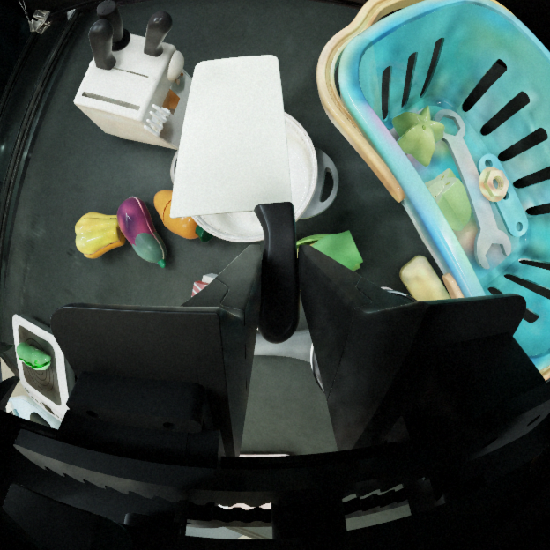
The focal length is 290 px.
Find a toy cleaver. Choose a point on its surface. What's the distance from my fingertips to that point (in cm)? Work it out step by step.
Where the fingertips would meet: pixel (275, 258), depth ≈ 11.1 cm
Toy cleaver: pixel (233, 130), depth ≈ 11.5 cm
Ahead = object depth − fingertip depth = 11.5 − 11.1 = 0.4 cm
Right of the fingertips ≈ -1.7 cm
Down from the fingertips ≈ -5.4 cm
Straight-line distance = √(ahead² + right² + down²) = √(0.4² + (-1.7)² + (-5.4)²) = 5.7 cm
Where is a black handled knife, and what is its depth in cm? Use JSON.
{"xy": [101, 26], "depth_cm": 12.4}
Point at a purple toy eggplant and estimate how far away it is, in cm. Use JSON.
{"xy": [130, 212], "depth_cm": 28.2}
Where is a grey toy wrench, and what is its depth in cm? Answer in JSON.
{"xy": [495, 236], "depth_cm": 20.6}
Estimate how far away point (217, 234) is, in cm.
23.1
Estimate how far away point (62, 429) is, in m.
0.037
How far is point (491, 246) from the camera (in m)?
0.214
